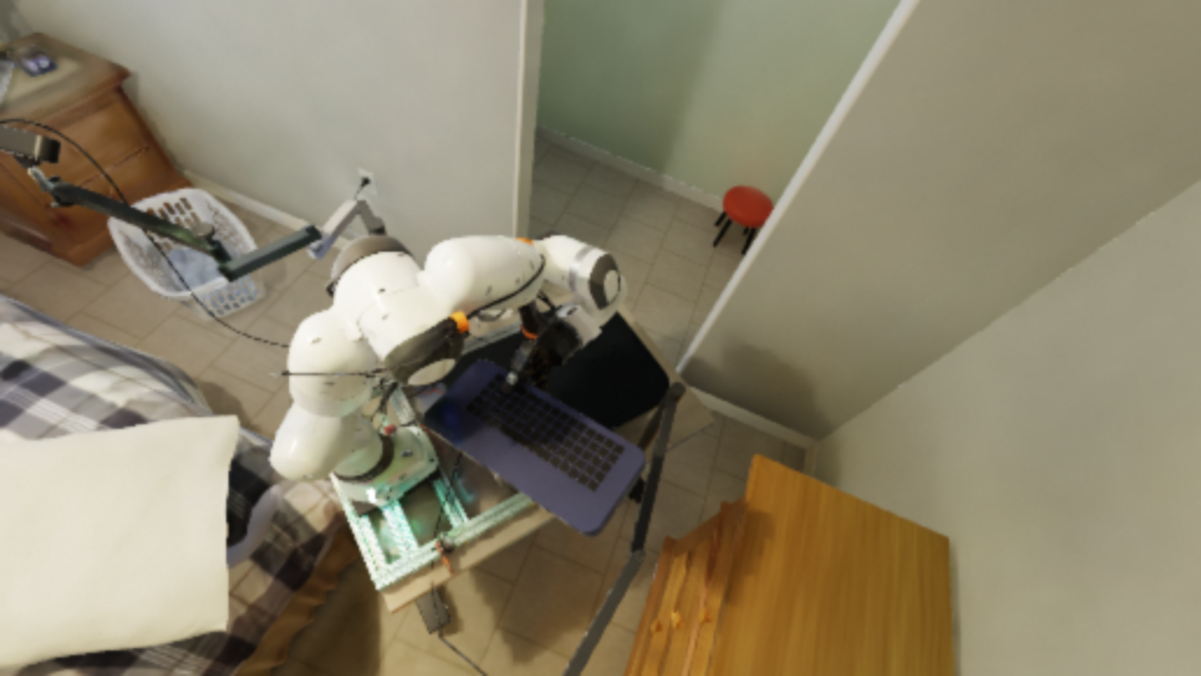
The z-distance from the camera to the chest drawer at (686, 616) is 53.4 inches.
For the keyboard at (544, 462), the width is 6.6 inches.
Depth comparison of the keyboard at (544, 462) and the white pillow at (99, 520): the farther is the white pillow.
